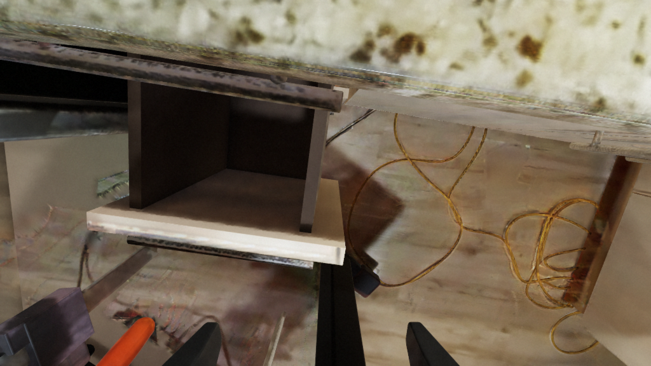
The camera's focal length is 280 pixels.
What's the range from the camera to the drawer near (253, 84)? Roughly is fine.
15cm.
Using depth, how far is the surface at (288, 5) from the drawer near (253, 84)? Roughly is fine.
8cm.
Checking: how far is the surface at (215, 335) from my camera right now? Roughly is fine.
10cm.
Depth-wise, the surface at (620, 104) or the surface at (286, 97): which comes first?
The surface at (620, 104).
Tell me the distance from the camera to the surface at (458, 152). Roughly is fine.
93cm.
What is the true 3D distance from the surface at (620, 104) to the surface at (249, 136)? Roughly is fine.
47cm.
